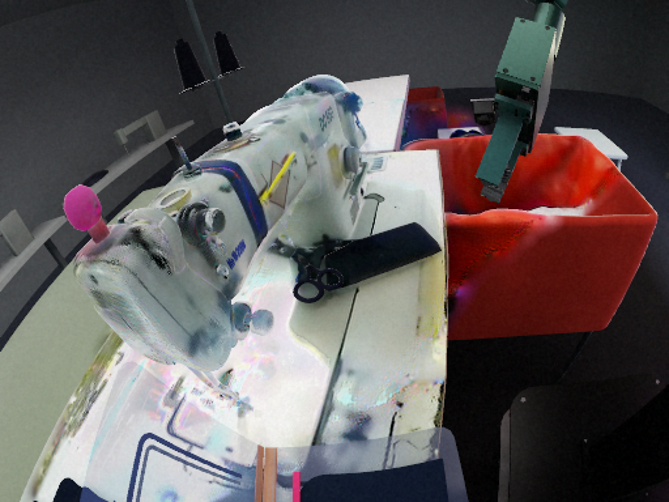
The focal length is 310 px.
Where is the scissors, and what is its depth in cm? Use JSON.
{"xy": [336, 272], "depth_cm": 44.9}
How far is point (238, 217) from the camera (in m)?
0.26
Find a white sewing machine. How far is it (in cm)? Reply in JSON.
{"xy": [179, 284], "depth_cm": 20.2}
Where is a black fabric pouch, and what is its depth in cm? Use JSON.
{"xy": [367, 256], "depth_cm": 47.1}
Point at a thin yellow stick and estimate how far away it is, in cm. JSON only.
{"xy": [280, 175], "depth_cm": 31.6}
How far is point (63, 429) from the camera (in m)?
0.32
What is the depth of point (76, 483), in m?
0.24
